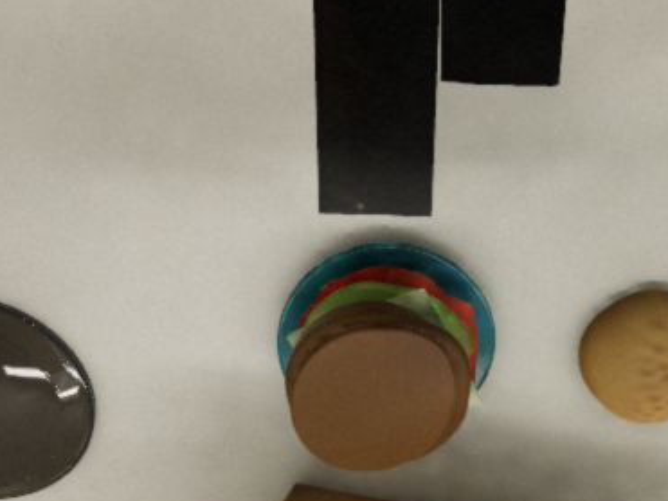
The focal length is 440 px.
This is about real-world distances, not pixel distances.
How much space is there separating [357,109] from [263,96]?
3.8 centimetres

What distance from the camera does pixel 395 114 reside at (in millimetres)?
176

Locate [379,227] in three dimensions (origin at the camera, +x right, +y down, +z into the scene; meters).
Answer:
(0.022, -0.011, 0.198)

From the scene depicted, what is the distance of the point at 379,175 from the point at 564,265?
9.6cm

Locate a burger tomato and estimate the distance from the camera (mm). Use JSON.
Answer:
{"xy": [469, 319], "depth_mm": 186}

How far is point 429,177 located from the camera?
185 mm

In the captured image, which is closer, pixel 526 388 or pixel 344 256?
pixel 344 256

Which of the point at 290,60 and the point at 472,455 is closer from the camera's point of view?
the point at 290,60

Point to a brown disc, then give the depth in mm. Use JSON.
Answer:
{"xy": [361, 391], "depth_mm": 175}

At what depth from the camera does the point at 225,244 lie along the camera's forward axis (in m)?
0.21

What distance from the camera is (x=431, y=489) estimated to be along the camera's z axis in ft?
0.82

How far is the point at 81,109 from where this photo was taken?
19.8cm

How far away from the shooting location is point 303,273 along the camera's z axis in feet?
0.70

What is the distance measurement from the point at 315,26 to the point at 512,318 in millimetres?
157

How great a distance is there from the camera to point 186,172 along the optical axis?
20.1 cm

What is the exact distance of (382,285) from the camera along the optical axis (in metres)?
0.18

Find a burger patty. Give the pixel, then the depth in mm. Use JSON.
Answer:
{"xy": [357, 318], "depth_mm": 168}

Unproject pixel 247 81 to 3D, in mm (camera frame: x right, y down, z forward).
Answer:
(-34, -70, 182)

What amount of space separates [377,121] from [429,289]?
0.240ft

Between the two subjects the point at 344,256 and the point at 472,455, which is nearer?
the point at 344,256
